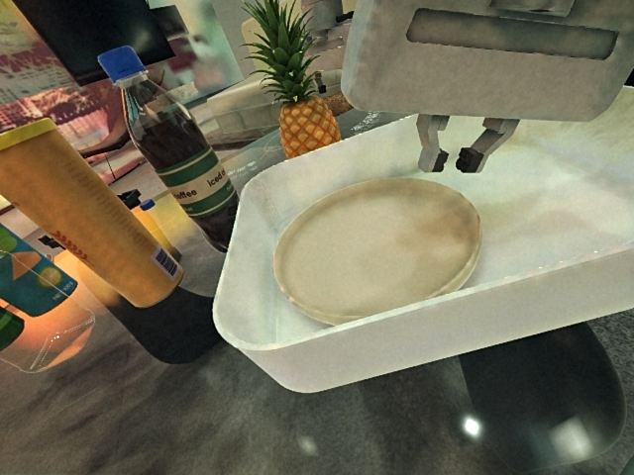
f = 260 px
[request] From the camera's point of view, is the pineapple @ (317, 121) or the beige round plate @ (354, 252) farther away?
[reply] the pineapple
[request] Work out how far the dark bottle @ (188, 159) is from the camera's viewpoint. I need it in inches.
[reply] 10.4 inches
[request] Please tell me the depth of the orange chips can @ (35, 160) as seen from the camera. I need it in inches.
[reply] 8.5 inches
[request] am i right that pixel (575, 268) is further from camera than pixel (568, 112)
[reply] nope
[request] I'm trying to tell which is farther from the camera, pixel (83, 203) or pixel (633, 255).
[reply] pixel (83, 203)
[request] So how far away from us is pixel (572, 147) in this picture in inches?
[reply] 10.7 inches
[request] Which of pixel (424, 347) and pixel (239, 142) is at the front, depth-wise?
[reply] pixel (424, 347)
